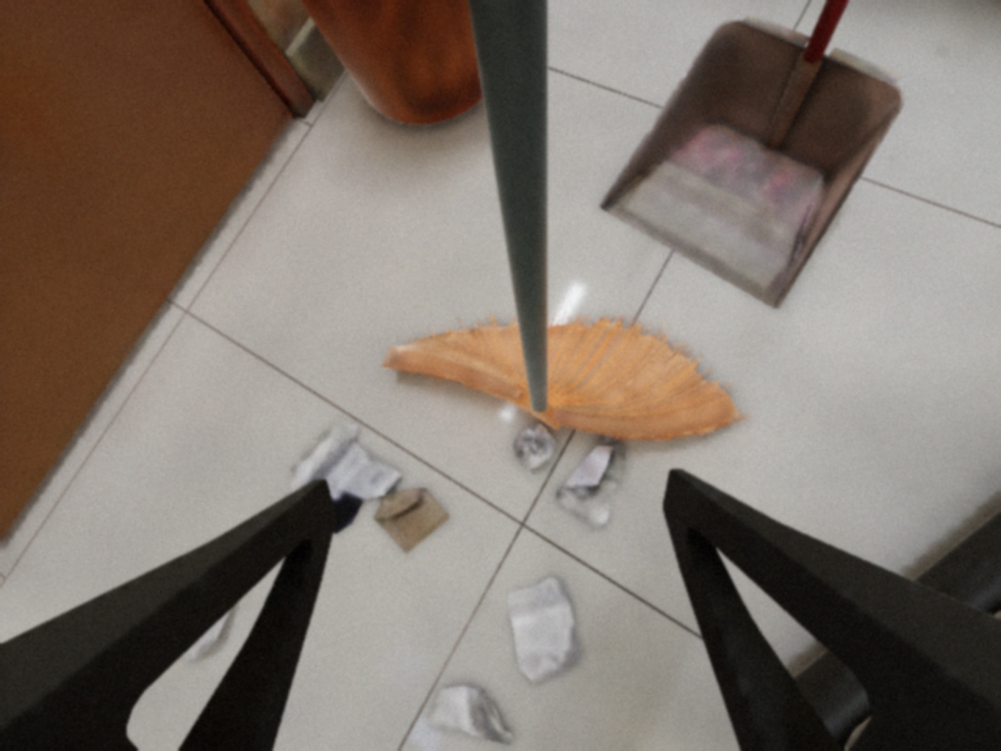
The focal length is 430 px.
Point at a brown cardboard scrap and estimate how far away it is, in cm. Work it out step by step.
Pixel: (416, 512)
Endpoints: (386, 532), (431, 494)
Size in pixels = √((431 - 386)² + (532 - 494)²) = 59 px
Physical size ≈ 7.5 cm
Distance from the camera = focal length · physical size / size in pixels = 430 · 7.5 / 59 = 54.7 cm
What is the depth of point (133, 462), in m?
0.623
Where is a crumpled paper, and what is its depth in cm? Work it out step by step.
Pixel: (590, 477)
Endpoints: (575, 514), (625, 453)
Size in pixels = √((625 - 575)² + (514 - 453)²) = 79 px
Physical size ≈ 9.6 cm
Distance from the camera = focal length · physical size / size in pixels = 430 · 9.6 / 79 = 52.3 cm
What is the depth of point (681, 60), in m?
0.624
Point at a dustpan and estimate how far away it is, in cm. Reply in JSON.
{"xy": [803, 146], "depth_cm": 54.8}
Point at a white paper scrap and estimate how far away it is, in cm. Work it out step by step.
Pixel: (554, 639)
Endpoints: (514, 636), (573, 623)
Size in pixels = √((573 - 514)² + (636 - 623)²) = 60 px
Physical size ≈ 7.1 cm
Distance from the camera = focal length · physical size / size in pixels = 430 · 7.1 / 60 = 50.9 cm
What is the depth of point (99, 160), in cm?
50.8
